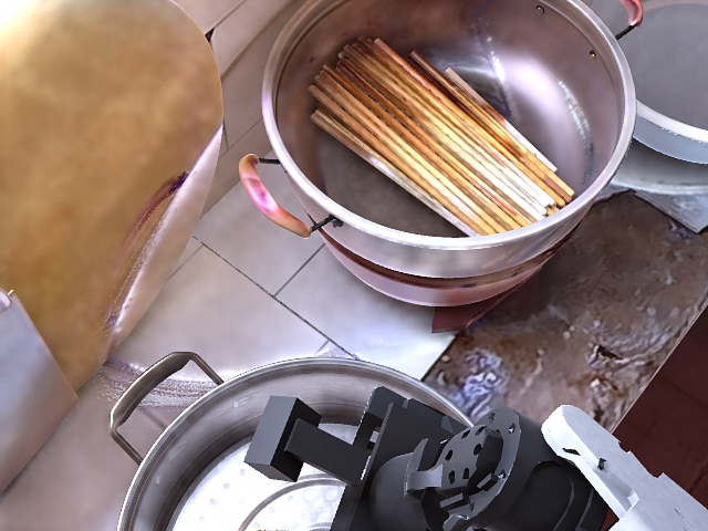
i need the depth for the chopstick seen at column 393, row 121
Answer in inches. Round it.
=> 37 inches
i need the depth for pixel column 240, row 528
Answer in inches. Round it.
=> 35 inches
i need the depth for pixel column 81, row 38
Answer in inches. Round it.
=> 27 inches
